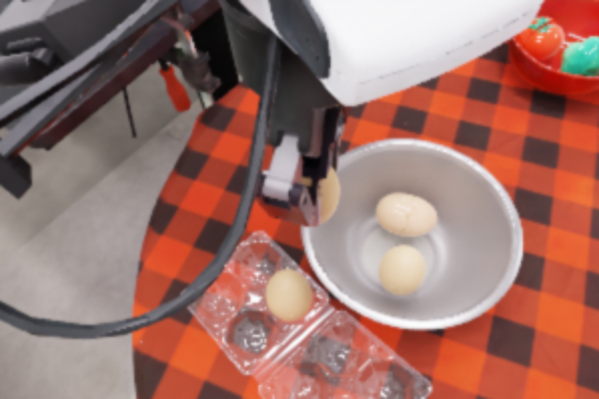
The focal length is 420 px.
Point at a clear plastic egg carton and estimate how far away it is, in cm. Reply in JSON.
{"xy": [313, 395], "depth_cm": 38.2}
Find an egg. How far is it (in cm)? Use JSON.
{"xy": [397, 273], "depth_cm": 38.5}
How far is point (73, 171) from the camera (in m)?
1.48
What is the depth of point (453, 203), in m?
0.44
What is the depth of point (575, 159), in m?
0.50
